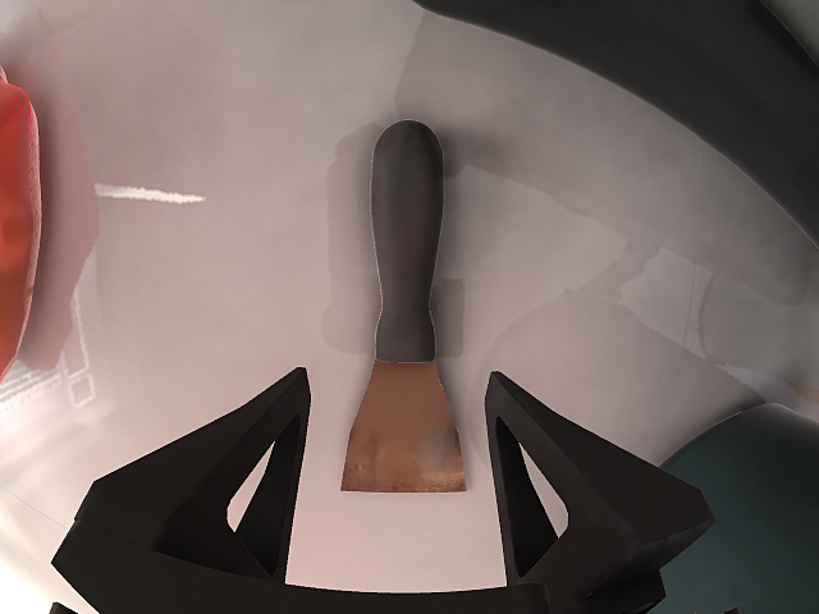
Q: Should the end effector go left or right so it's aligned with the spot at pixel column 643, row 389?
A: Right!
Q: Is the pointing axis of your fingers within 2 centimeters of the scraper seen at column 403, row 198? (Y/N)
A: N.
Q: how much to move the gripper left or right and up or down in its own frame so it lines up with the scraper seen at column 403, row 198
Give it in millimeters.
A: Move the gripper 2 millimeters to the right and 46 millimeters up.
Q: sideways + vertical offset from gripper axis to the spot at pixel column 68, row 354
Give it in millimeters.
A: The sideways and vertical offset from the gripper's axis to the spot at pixel column 68, row 354 is 243 millimeters to the left and 40 millimeters down.
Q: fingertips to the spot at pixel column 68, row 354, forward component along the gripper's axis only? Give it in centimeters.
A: 5.5 centimeters ahead.
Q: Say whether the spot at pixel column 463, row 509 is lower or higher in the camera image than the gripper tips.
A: In the camera image, the spot at pixel column 463, row 509 appears lower than the gripper tips.
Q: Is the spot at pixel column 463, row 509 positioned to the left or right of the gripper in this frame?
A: Looks like right.
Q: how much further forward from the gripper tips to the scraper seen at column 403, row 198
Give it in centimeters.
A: Around 6.0 centimeters to go.
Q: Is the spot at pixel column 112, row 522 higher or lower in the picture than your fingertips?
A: The spot at pixel column 112, row 522 is lower in the picture.
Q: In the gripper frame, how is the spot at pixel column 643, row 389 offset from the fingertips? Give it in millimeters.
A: The hand-frame displacement from the fingertips to the spot at pixel column 643, row 389 is 149 millimeters to the right, 59 millimeters down and 48 millimeters forward.
